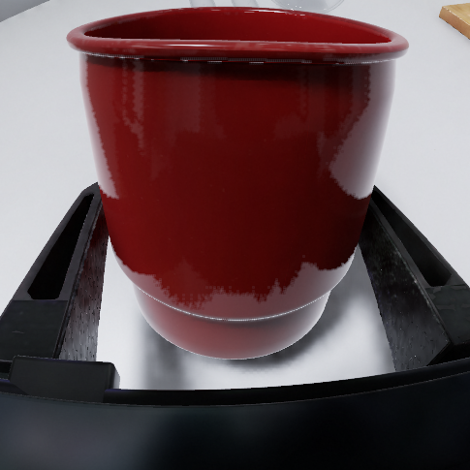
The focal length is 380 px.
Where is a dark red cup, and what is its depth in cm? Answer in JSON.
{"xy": [246, 227], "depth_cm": 7.2}
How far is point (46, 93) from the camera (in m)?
0.217
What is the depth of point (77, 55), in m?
0.236
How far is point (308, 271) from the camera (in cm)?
8.3
